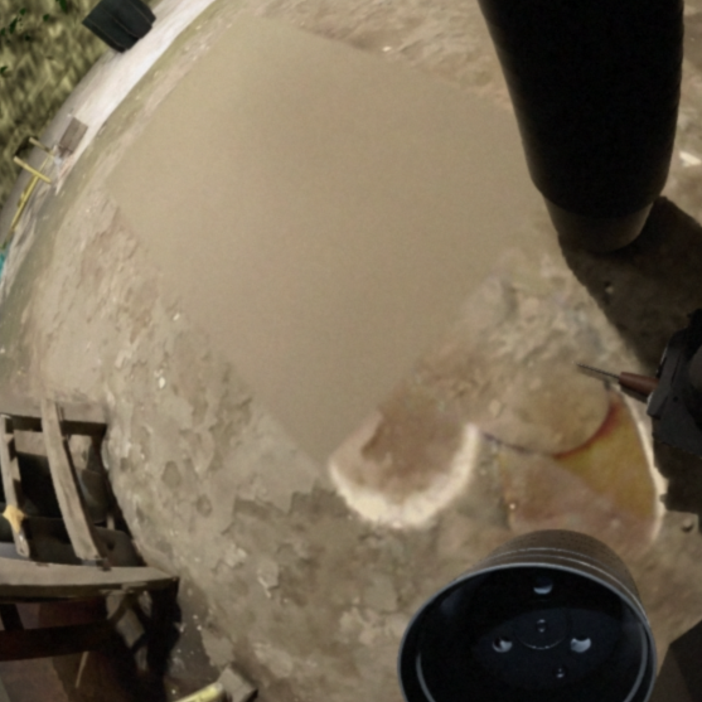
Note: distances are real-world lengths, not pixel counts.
The point at column 71, row 407 lies at a distance from the point at column 533, row 445 of about 0.814 metres.
The z-distance from the camera to the point at column 301, row 469 is 0.491 metres.
Between the point at column 206, row 290 and the point at column 408, row 67, the distance is 0.516 metres.
Measured from the camera, the farther of the point at column 408, row 67 and the point at column 71, row 407 is the point at column 71, row 407.
The point at column 301, row 469 and the point at column 506, row 71 are 0.464 metres apart.
For the point at column 533, row 445 versus the point at column 506, row 71, the deeper object is the point at column 533, row 445.
The distance between the camera and the point at column 206, row 290 comes out to 0.668 metres.
